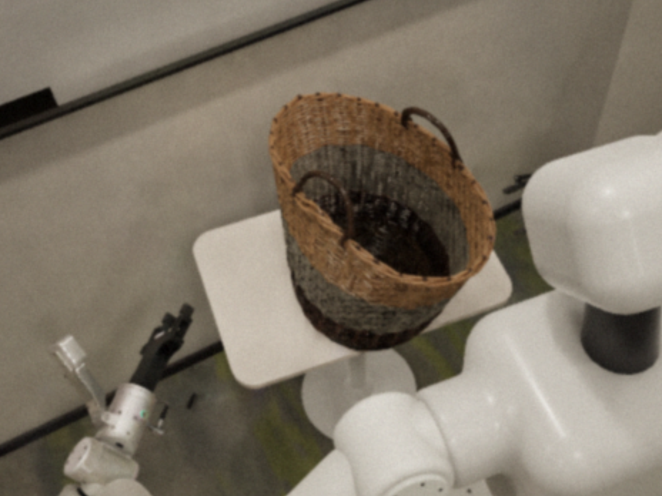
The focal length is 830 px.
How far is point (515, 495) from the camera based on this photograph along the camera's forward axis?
2.639ft

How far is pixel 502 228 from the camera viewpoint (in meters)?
2.45

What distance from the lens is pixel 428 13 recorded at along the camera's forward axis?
1.75 metres

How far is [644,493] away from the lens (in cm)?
79.7

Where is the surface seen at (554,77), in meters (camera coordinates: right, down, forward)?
(0.577, -0.441, 2.126)

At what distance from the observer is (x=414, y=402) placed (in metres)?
0.80

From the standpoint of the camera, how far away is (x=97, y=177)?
64.17 inches

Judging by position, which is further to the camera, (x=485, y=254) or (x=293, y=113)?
(x=293, y=113)

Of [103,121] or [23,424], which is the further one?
[23,424]

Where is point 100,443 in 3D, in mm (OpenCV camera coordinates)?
(-311, 265, 1125)

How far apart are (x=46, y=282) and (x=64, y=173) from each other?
30.1 cm

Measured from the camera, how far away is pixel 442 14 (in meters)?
1.77

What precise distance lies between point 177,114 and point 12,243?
41.6 cm

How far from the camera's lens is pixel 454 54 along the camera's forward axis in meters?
1.88

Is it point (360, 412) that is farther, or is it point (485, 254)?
point (485, 254)

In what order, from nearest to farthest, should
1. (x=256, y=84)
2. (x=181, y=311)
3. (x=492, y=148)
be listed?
(x=181, y=311) → (x=256, y=84) → (x=492, y=148)

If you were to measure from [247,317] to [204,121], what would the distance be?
0.40 m

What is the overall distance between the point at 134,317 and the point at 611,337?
57.31 inches

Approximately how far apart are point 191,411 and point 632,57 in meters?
1.51

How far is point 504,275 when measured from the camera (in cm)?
166.9

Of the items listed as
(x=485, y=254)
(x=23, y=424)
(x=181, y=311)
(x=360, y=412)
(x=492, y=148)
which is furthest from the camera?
(x=492, y=148)

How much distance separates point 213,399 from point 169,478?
22.9 cm

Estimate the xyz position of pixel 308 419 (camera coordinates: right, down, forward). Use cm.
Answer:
(-5.7, 44.1, 212.7)
